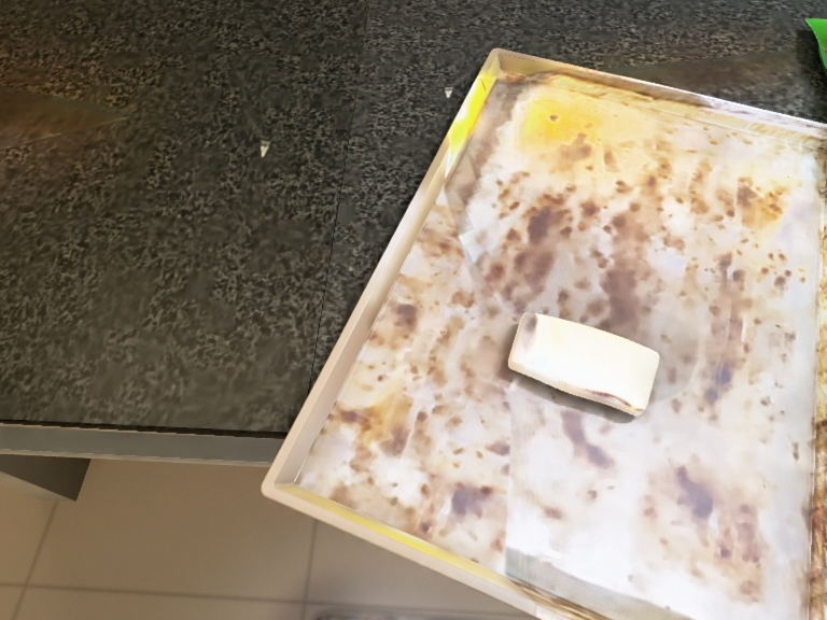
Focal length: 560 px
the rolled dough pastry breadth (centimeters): 7
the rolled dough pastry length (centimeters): 13
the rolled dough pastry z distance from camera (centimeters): 50
